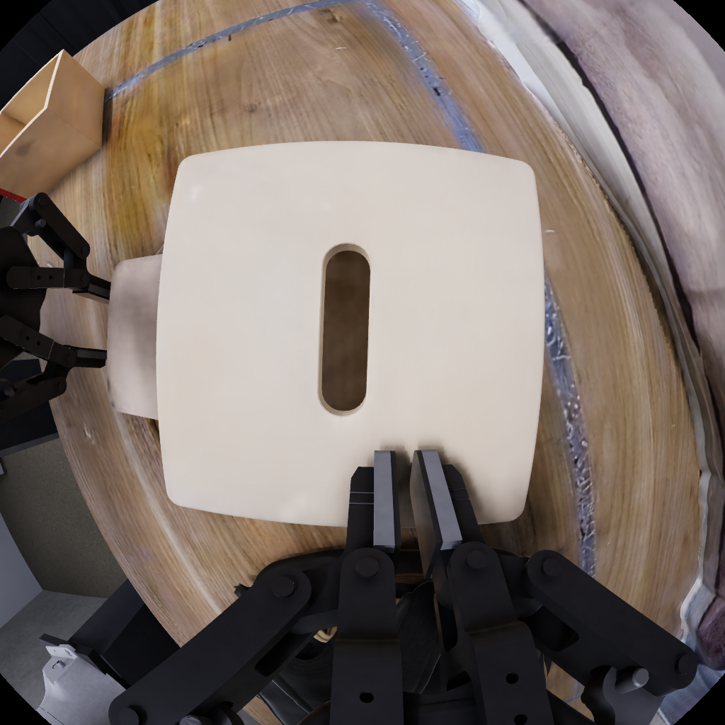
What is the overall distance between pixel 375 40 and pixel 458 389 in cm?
33.1

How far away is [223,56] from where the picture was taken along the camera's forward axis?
20.6cm

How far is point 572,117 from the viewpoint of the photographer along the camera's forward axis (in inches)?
7.39

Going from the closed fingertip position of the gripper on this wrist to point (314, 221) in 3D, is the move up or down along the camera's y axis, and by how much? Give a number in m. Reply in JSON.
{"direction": "up", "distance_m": 0.089}

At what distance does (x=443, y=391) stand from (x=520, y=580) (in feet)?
0.219

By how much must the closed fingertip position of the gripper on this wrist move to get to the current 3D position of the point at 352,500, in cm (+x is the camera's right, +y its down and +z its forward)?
(-1.6, 0.0, -1.4)

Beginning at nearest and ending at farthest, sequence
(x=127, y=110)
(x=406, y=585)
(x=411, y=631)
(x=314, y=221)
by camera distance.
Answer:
(x=314, y=221) → (x=411, y=631) → (x=406, y=585) → (x=127, y=110)

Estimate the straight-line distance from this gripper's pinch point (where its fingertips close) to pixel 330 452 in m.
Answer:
0.028

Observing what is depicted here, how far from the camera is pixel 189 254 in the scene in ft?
0.357

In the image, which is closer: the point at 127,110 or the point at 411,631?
the point at 411,631

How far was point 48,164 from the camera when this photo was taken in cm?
17.9

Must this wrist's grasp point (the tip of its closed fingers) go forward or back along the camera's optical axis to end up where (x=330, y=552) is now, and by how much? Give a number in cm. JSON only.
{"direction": "forward", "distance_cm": 11.1}

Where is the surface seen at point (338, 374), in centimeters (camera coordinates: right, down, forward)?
(-1.5, 0.8, 21.3)

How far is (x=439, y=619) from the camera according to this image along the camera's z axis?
2.61 inches

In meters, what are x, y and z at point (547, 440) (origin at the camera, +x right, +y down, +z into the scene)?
(0.146, 0.061, 0.226)

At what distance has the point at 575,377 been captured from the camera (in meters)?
0.223

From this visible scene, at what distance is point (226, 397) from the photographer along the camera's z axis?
112 mm

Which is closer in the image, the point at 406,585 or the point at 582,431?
the point at 406,585

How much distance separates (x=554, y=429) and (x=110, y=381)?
0.324 m

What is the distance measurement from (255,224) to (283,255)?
0.017 m

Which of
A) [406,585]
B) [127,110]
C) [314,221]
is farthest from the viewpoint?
[127,110]

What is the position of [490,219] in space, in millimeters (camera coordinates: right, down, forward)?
(47, -53, 108)

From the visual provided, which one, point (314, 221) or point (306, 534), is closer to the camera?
point (314, 221)

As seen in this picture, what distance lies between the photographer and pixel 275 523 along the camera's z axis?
0.230m

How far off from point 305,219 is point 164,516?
270 millimetres

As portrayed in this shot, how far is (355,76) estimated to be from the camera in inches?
8.24
